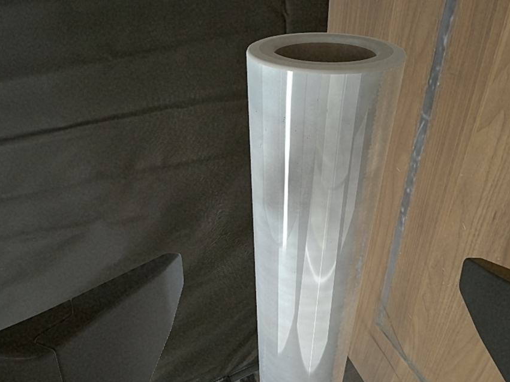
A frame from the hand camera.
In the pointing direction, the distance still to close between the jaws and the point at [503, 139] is 30cm.
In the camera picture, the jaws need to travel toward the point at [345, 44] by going up.
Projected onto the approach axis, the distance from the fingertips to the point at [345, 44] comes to 3cm.
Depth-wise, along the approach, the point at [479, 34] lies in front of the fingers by 34cm.
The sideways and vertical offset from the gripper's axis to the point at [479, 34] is 19cm right and 9cm up.
